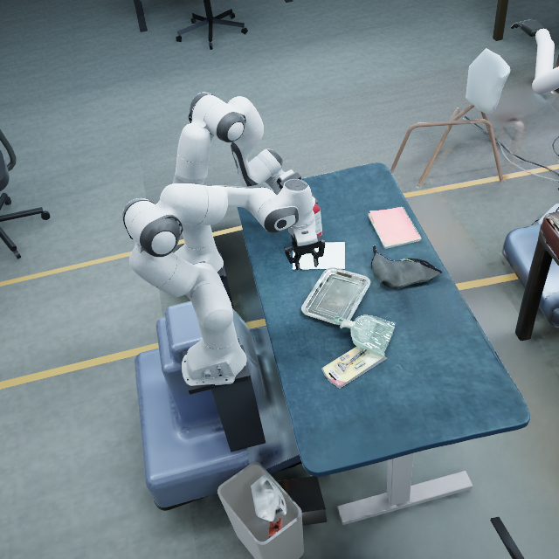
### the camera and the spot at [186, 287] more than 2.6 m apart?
no

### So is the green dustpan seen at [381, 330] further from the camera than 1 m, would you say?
yes

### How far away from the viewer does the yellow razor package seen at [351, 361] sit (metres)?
Estimated at 2.16 m.

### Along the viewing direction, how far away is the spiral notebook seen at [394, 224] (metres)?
Roughly 2.62 m from the viewpoint.

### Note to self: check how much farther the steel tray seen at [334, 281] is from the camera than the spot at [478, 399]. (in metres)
Estimated 0.42 m.

